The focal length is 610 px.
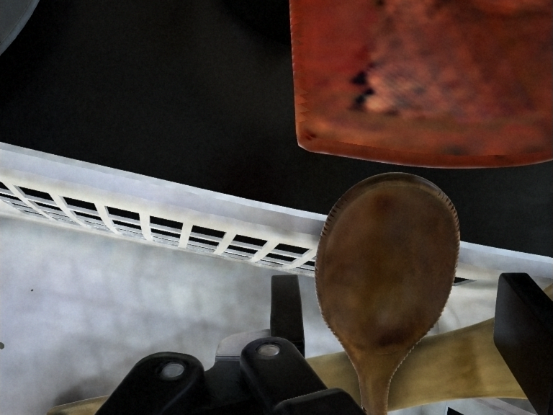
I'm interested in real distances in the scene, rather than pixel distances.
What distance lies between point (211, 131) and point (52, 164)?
132 mm

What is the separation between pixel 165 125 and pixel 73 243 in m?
0.07

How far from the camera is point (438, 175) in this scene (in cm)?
30.9

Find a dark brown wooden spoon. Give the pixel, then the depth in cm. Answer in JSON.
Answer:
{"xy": [368, 293], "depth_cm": 18.5}

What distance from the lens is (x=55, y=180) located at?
0.556ft

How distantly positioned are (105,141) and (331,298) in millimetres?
156

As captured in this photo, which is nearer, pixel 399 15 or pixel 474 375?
pixel 399 15

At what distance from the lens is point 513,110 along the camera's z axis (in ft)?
0.27

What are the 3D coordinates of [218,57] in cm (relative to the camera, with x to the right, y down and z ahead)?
(-2.8, -7.4, 29.9)

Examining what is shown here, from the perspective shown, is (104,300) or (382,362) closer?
(382,362)

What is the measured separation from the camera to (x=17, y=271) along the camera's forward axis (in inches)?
10.78

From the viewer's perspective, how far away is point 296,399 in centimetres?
9.7

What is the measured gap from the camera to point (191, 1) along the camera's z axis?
30.0 cm

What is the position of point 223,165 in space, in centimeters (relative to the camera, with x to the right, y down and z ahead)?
(-2.5, -2.0, 29.4)

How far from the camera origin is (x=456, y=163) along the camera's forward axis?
0.08 meters

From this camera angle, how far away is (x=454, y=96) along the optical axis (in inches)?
3.27

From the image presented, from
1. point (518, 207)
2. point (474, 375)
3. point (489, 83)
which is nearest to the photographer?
point (489, 83)

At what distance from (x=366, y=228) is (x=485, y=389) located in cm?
7.1
